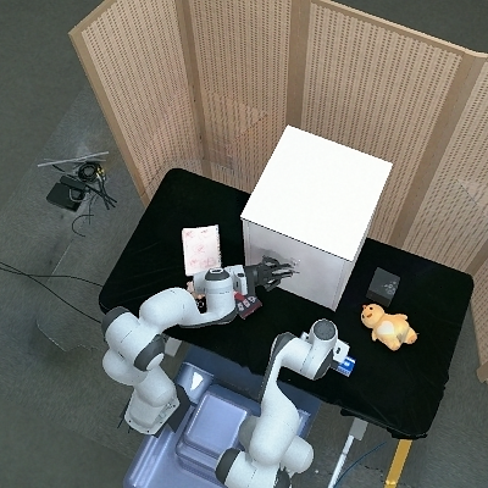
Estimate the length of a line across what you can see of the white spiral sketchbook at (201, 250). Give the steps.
Actual size ~ 15.2 cm
Opposite edges: (184, 252), (220, 248)
Size in pixels = sqrt((220 - 184)**2 + (252 - 248)**2) = 36 px
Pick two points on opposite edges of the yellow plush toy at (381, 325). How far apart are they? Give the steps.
Actual size ~ 22.8 cm
Opposite edges: (361, 318), (417, 339)
Size in pixels = sqrt((417 - 361)**2 + (339 - 318)**2) = 60 px
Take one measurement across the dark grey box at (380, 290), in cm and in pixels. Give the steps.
Actual size ~ 12.3 cm
Opposite edges: (376, 301), (389, 273)
Size in pixels = sqrt((389 - 376)**2 + (301 - 273)**2) = 31 px
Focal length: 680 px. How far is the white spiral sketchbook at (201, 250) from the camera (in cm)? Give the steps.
Depth = focal length * actual size / size in pixels = 680 * 15.2 / 36 = 287.1 cm
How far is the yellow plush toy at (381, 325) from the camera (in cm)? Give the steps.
Depth = focal length * actual size / size in pixels = 680 * 22.8 / 60 = 258.4 cm
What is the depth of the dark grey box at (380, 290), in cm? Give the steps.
Depth = focal length * actual size / size in pixels = 680 * 12.3 / 31 = 269.8 cm
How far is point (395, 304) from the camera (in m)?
2.761
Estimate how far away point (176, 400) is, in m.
2.598
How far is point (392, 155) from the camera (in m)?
2.707
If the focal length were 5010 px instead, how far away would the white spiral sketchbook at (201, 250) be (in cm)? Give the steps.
Depth = focal length * actual size / size in pixels = 5010 * 15.2 / 36 = 2115.3 cm
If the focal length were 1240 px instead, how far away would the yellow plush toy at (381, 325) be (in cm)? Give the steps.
Depth = focal length * actual size / size in pixels = 1240 * 22.8 / 60 = 471.2 cm
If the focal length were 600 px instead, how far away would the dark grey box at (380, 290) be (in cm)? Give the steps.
Depth = focal length * actual size / size in pixels = 600 * 12.3 / 31 = 238.1 cm
